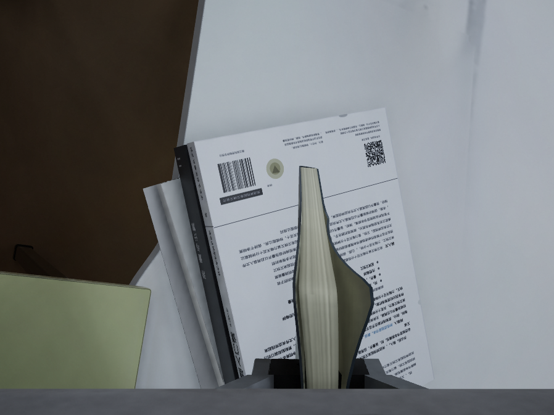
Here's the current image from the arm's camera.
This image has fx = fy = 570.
wrist-cam fingertip alignment to the spot at pixel (x=260, y=120) - left by 3.5 cm / up by 10.9 cm
wrist-cam fingertip alignment to the spot at pixel (x=193, y=121) - left by 8.8 cm / up by 10.6 cm
the spot at pixel (x=78, y=363) ahead of fingertips along the gripper's axis - 21.9 cm
the black spined book at (x=214, y=303) forward separation from the jaw tips along the gripper's pointing direction - 25.9 cm
the thin white book at (x=190, y=308) lateral offset from jaws - left by 9.1 cm
the spot at pixel (x=78, y=363) sideways distance from gripper - left by 16.0 cm
gripper lateral delta to the black spined book at (x=214, y=303) - left by 6.8 cm
camera-to-thin white book at (x=190, y=308) distance - 46.5 cm
